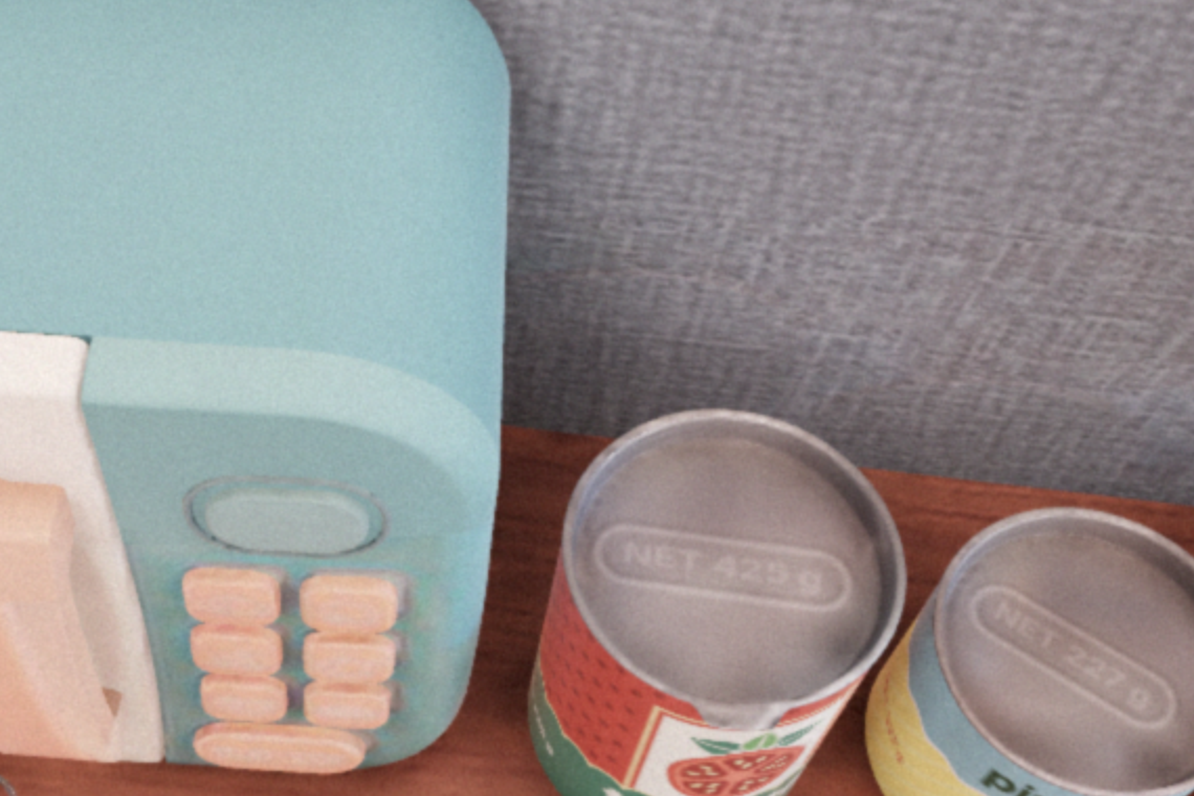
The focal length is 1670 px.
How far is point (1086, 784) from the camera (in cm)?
33.2
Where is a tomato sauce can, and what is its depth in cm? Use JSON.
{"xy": [658, 778], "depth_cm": 33.8}
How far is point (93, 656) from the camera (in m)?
0.333
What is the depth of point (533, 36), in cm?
32.2
